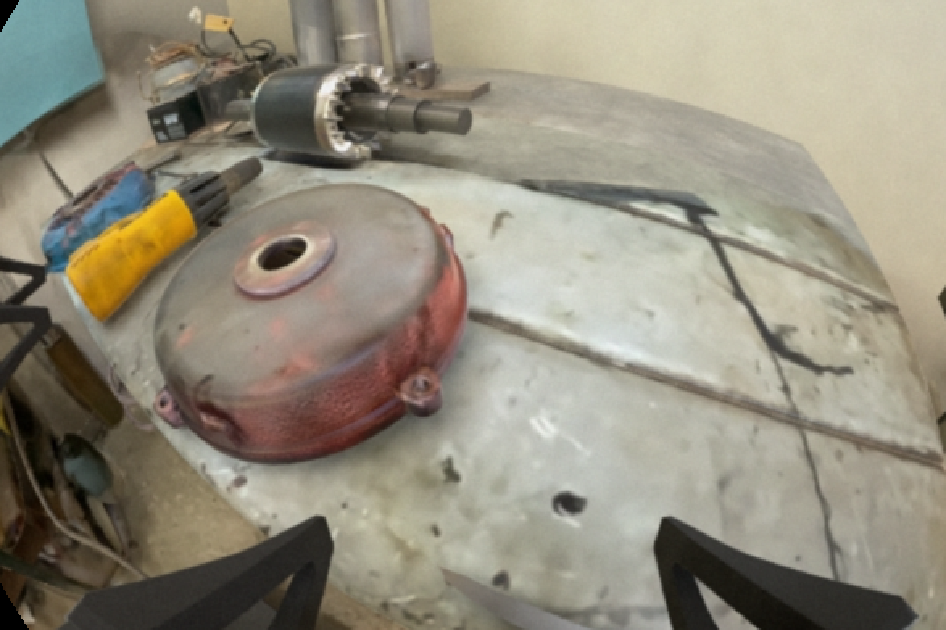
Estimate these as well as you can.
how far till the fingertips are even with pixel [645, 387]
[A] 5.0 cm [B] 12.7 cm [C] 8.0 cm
B

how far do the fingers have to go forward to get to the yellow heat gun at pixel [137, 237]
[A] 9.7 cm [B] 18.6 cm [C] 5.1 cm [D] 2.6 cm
B

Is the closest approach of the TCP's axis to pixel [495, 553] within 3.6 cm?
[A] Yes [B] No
B

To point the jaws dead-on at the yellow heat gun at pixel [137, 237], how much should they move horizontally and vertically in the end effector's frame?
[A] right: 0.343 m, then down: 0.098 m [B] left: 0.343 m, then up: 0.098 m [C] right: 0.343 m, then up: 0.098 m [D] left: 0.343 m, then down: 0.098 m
B

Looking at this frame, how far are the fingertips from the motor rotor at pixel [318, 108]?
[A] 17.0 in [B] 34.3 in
A

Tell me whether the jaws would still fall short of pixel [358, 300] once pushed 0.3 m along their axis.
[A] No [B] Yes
A

